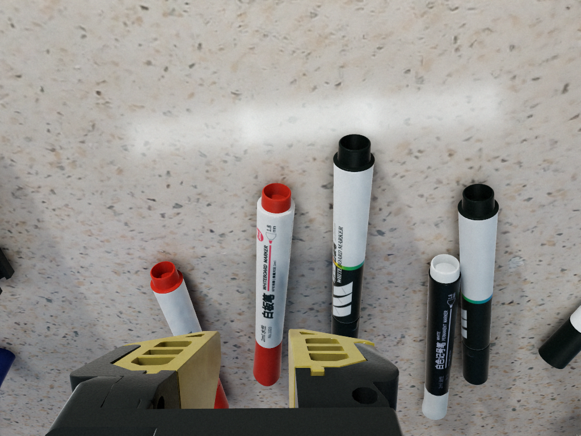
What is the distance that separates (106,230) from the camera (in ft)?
0.79

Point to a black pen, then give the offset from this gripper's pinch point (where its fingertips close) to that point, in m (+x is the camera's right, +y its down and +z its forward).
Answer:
(437, 352), offset (0.096, 0.029, 0.089)

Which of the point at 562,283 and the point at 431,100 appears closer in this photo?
the point at 431,100

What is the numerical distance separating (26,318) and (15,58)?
6.61 inches

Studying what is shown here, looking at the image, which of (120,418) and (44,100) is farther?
(44,100)

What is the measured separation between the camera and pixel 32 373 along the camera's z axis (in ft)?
1.08

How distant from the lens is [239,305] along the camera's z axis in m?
0.27

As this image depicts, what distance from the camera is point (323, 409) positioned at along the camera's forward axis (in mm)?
99

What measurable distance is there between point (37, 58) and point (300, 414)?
0.533 ft

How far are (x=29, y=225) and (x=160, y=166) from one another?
0.262 ft

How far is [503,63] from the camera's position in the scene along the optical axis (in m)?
0.18

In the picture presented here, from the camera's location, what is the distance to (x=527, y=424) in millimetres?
355

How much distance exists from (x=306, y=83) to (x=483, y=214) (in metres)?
0.09

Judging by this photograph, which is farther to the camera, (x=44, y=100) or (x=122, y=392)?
(x=44, y=100)

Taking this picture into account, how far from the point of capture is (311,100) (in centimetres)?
19.1

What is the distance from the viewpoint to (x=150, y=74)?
0.18m

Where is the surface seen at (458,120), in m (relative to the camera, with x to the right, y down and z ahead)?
(0.067, -0.039, 0.194)

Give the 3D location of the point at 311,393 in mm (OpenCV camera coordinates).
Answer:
(5, 40, 111)
